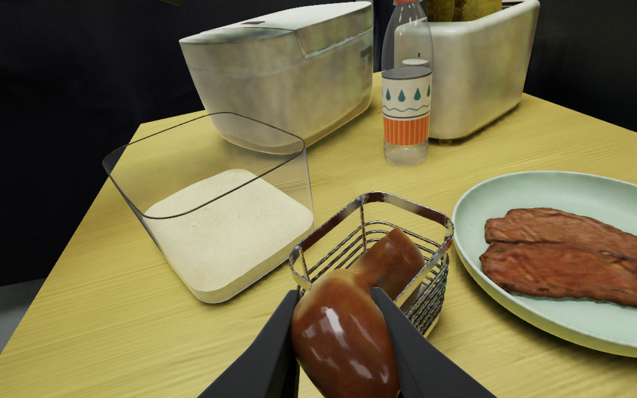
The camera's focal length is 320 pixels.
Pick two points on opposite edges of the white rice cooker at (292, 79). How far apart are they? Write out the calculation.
Physical size ≈ 30.5 cm
Edge pixels: (202, 103), (373, 58)
Size in the image = √((373 − 202)² + (103 − 58)²) = 177 px
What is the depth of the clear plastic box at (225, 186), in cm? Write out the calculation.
Physical size ≈ 16.6 cm
Edge pixels: (151, 238), (299, 136)
Size in the image = √((299 − 151)² + (238 − 136)²) = 180 px
Depth = focal length × physical size ÷ size in the image = 320 × 16.6 ÷ 180 = 29.5 cm
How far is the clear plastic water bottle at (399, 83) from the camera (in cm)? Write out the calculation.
Physical size ≈ 6.1 cm
Edge pixels: (381, 83), (431, 83)
Size in the image = 431 − 381 = 50 px
Depth = focal length × physical size ÷ size in the image = 320 × 6.1 ÷ 50 = 39.0 cm
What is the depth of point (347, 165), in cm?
49.6
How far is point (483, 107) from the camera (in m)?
0.490
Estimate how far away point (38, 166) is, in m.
1.036
